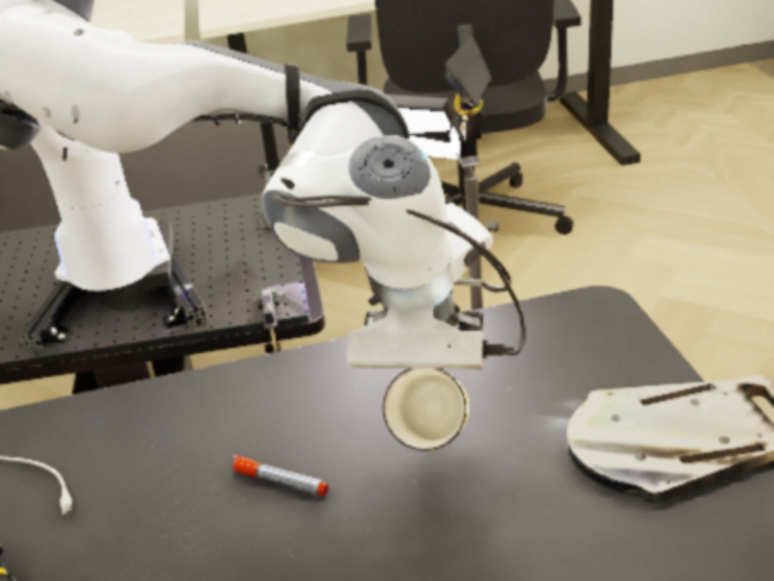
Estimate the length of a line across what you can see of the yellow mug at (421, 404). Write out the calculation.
Real size ≈ 9.4 cm
Edge pixels: (395, 378), (455, 438)
Size in the image = √((455 - 395)² + (438 - 378)²) = 85 px
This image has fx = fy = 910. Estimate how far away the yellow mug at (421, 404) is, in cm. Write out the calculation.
Depth = focal length × real size / size in the image = 910 × 9.4 / 85 = 100.6 cm
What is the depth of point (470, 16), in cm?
236.9
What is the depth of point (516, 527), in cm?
101.0
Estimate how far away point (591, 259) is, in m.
2.754
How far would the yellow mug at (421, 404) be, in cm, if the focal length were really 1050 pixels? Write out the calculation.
Depth = focal length × real size / size in the image = 1050 × 9.4 / 85 = 116.1 cm
